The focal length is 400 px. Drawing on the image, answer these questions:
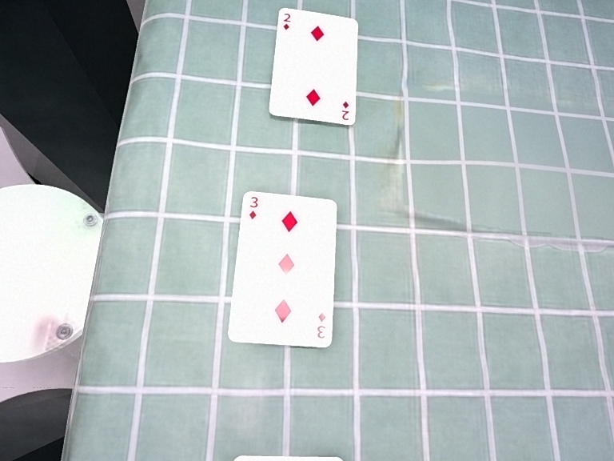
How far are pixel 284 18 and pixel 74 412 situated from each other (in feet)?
0.898

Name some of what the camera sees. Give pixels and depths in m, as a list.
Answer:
- playing card (314, 92): 0.264 m

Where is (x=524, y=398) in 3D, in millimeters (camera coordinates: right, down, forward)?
(126, 97, 231)

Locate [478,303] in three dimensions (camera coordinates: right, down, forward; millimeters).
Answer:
(105, 45, 243)

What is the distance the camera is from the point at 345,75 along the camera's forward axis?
0.891 ft

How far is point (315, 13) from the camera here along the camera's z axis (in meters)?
0.283

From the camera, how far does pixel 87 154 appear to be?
57.9 cm

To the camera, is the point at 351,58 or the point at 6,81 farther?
the point at 6,81

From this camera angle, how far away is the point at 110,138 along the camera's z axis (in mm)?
530

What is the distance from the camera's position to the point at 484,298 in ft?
0.803

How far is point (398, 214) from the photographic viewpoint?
25.4 cm

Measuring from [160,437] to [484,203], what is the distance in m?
0.234

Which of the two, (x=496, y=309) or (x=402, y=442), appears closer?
(x=402, y=442)

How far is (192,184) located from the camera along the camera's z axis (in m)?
0.239

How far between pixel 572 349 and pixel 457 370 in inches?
3.01

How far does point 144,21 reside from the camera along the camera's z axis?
0.278 metres

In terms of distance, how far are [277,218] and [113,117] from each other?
0.353 m
